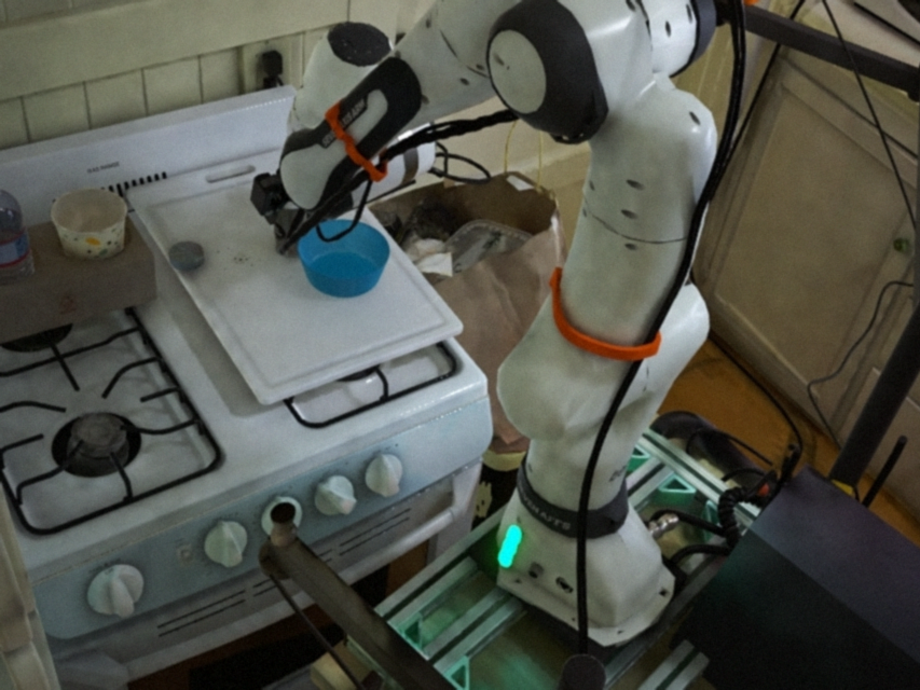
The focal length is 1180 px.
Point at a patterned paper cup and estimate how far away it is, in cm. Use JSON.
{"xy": [93, 225], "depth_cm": 150.7}
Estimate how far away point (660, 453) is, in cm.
156.6
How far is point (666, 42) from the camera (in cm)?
97.9
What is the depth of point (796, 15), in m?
2.40
